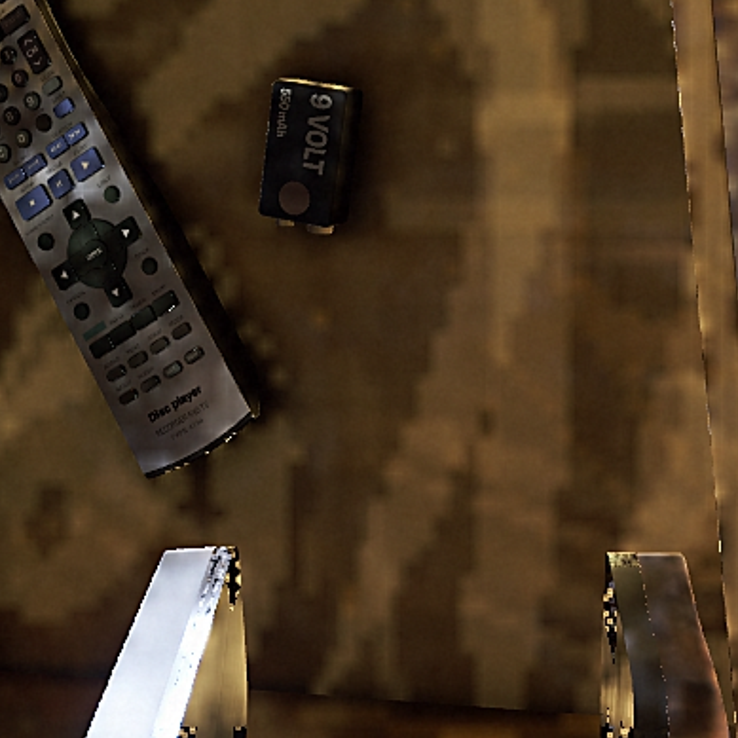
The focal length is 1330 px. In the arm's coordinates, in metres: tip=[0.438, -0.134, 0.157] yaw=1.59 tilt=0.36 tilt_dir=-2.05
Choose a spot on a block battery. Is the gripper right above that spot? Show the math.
Block battery: pixel (304, 175)
Where the gripper would land: (709, 305)
Gap right in the image ~ -0.144 m
Gap up in the image ~ 0.018 m
Image right, in the arm's axes = (cos(yaw), sin(yaw)) = (cos(1.59), sin(1.59)) = (-0.019, 1.000)
Image up, in the arm's axes = (-sin(yaw), cos(yaw)) = (-1.000, -0.019)
Move = gap right * image right + gap up * image up = -0.144 * (-0.019, 1.000) + 0.018 * (-1.000, -0.019) = (-0.015, -0.144) m
Target = tip + move = (0.438, -0.134) + (-0.015, -0.144) = (0.423, -0.278) m
Length of the move = sqrt((-0.015)**2 + (-0.144)**2) = 0.145 m
Lined up (within 0.02 m)? 0.145 >= 0.02, so no
